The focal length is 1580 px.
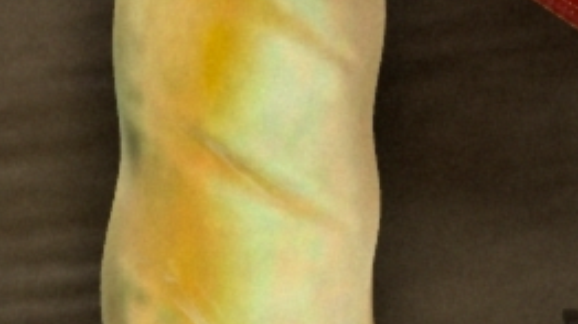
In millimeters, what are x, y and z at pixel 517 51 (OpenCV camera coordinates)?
(27, -13, 185)

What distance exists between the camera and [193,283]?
0.165 metres

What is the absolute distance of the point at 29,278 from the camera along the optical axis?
0.190 meters

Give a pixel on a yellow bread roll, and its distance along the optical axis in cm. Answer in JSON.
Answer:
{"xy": [208, 320], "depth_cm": 16.5}

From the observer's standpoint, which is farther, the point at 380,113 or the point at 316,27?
the point at 380,113

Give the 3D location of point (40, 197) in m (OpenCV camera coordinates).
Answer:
(-0.030, 0.004, 0.189)

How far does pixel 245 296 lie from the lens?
16.3 centimetres

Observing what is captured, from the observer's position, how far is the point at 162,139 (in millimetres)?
164

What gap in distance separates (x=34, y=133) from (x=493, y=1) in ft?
0.184

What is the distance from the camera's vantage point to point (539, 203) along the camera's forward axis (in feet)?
0.620

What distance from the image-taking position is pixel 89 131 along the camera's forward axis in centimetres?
18.7

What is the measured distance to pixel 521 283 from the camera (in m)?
0.191

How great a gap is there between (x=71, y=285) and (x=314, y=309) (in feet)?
0.125

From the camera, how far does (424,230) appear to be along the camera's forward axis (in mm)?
190

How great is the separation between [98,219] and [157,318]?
0.026 m
